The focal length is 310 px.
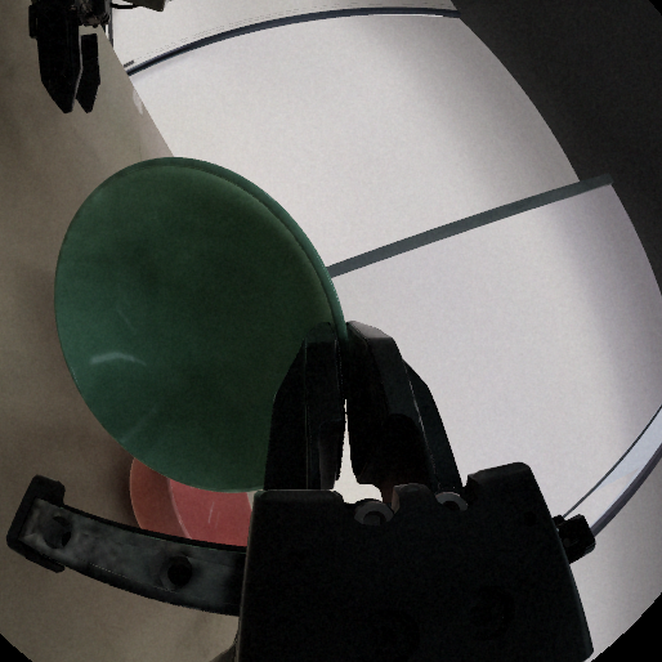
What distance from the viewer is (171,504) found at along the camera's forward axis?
0.457 ft

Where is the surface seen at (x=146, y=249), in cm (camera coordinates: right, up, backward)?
(-8.9, 3.8, -12.9)

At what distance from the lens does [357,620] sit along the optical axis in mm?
19

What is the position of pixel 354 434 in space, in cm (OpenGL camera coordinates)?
(0.6, -2.7, -7.9)

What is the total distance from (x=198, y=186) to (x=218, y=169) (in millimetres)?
27

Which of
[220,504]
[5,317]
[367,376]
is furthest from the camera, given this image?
[220,504]

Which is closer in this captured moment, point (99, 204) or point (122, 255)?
point (99, 204)

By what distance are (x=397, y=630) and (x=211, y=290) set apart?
0.150 meters

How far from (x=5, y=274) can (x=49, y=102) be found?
20.7 centimetres

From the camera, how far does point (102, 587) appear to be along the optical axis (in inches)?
3.87

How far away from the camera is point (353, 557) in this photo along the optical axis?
2.4cm

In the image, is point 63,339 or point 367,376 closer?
point 367,376

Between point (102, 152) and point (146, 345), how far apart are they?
0.318m

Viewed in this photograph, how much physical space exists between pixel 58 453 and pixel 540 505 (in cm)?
20.8

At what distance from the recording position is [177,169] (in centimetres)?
8.1

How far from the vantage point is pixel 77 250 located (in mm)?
100

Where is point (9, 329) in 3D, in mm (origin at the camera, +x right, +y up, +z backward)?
(-179, -4, -109)

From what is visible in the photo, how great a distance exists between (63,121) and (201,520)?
414 mm

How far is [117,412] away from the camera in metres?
0.128

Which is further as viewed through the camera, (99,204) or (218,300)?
(218,300)

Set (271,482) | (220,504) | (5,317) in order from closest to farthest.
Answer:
1. (271,482)
2. (5,317)
3. (220,504)

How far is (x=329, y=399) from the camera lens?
62 millimetres

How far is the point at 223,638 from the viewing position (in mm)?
163
